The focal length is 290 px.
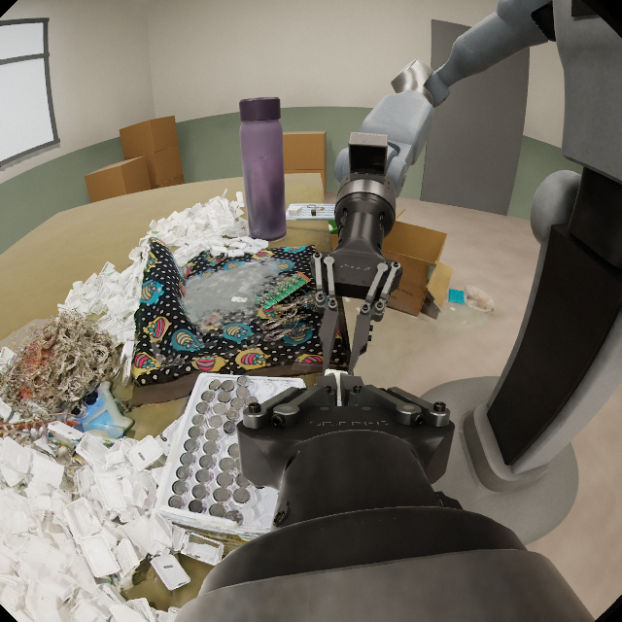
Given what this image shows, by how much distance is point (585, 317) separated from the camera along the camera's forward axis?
0.268m

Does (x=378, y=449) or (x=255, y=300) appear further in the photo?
(x=255, y=300)

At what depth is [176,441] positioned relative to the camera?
19.0 centimetres

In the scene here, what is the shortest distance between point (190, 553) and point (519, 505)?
731 millimetres

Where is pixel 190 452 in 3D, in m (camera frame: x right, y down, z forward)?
(-0.088, 0.103, 0.185)

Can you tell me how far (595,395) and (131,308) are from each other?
0.683 metres

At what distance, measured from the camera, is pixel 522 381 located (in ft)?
1.492

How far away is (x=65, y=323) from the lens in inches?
10.12

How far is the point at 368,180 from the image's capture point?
31.5 centimetres

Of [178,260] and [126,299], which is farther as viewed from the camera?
[178,260]

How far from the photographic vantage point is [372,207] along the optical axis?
0.990 ft

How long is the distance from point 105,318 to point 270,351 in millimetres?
246

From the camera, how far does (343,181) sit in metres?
0.343

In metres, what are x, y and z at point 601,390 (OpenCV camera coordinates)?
(0.439, 0.120, 0.279)

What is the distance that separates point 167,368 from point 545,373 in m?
0.548

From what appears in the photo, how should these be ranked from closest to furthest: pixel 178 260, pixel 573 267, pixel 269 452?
pixel 269 452
pixel 573 267
pixel 178 260

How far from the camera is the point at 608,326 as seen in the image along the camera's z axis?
23.2 cm

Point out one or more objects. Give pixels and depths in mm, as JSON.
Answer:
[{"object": "white plastic case", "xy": [146, 549], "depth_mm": 124}]
